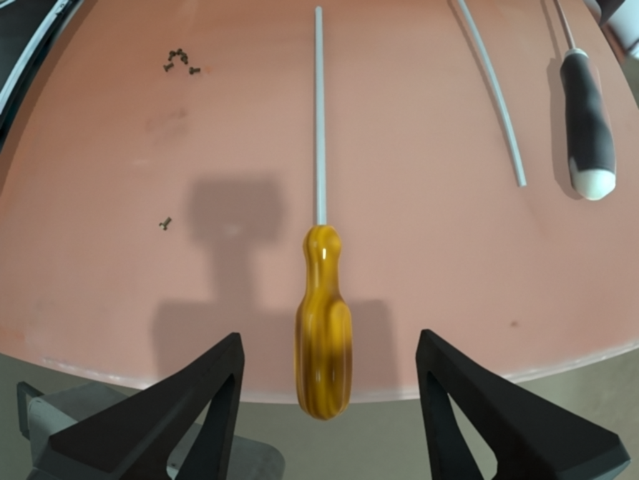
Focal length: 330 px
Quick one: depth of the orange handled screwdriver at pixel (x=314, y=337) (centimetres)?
12.4 centimetres
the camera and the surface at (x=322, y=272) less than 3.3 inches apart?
No
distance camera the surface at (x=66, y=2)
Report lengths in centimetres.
16.2 centimetres
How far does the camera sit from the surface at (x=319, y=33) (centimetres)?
16.8 centimetres
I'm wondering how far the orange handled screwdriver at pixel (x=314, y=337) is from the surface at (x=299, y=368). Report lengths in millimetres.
16 millimetres
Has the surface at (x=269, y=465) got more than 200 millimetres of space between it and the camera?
Yes
